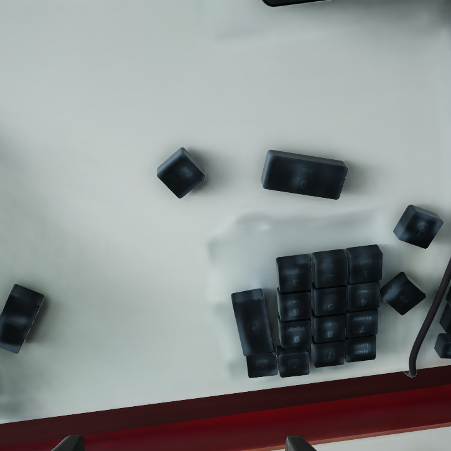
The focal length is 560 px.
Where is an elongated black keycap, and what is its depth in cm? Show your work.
Position in the image: (10, 330)
Opposite edges: (1, 312), (31, 325)
Size in pixels = sqrt((31 - 1)^2 + (325 - 312)^2) = 33 px
True size: about 1.6 cm
Distance = focal length * true size / size in pixels = 560 * 1.6 / 33 = 27.2 cm
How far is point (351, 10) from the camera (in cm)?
22.0
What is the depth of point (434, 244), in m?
0.270
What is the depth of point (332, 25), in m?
0.222
